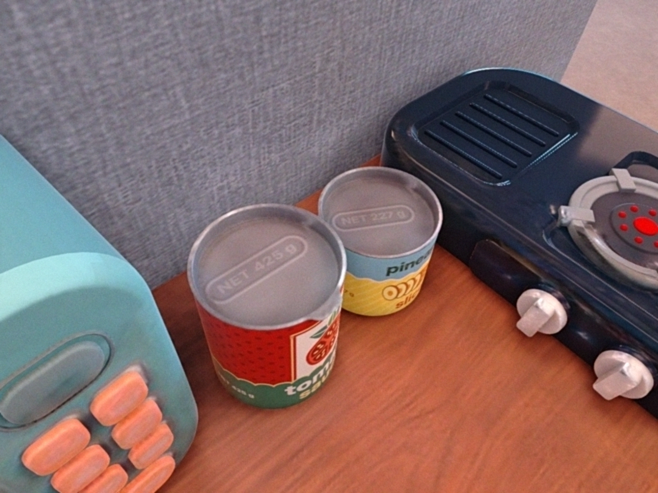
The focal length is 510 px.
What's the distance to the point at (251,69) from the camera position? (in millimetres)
256 mm.
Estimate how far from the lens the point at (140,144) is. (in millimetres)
238 mm.
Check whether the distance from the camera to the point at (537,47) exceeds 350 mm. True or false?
True.
